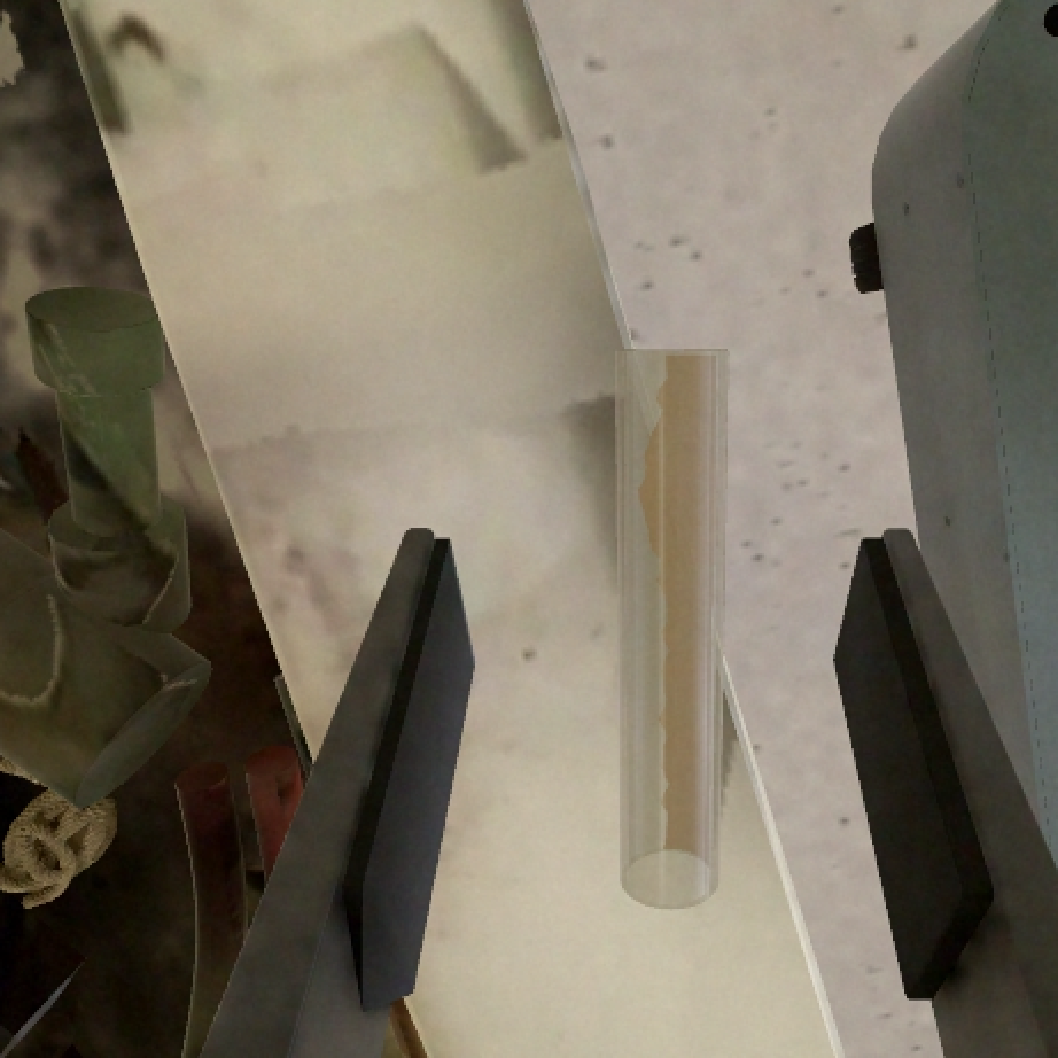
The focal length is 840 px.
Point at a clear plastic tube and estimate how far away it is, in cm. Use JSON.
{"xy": [662, 769], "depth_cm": 14.8}
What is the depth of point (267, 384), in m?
0.154
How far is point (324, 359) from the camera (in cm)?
15.3
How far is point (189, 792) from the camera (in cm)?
21.8
